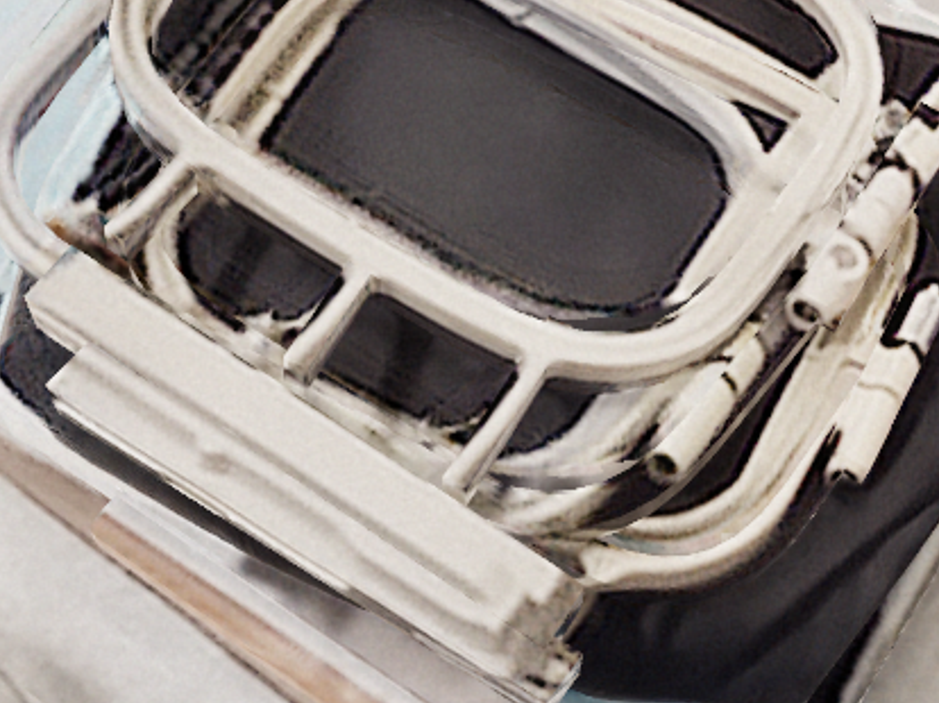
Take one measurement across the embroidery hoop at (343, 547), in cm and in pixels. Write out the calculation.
Real size ≈ 12.2 cm
Endpoints: (61, 368), (567, 690)
Size in pixels = √((567 - 61)² + (690 - 368)²) = 600 px
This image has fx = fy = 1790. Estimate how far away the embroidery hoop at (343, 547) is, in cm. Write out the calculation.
Depth = focal length × real size / size in pixels = 1790 × 12.2 / 600 = 36.4 cm
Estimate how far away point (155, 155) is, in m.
0.414
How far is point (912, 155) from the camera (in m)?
0.429
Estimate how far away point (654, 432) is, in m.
0.408
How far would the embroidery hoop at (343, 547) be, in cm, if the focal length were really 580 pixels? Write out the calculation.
Depth = focal length × real size / size in pixels = 580 × 12.2 / 600 = 11.8 cm
